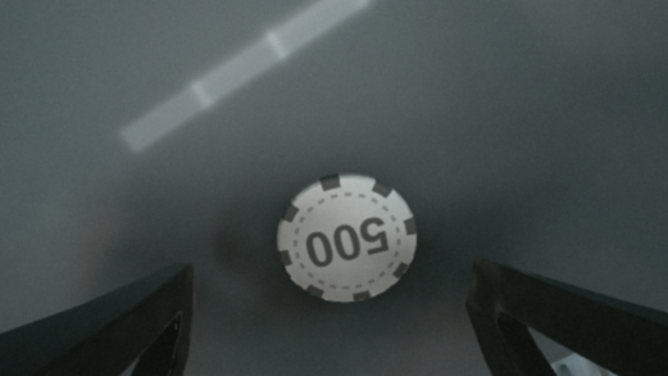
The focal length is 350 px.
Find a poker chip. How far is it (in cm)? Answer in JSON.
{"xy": [364, 229], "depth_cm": 9.9}
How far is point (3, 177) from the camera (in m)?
0.100
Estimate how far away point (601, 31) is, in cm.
8.9
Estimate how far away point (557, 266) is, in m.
0.105
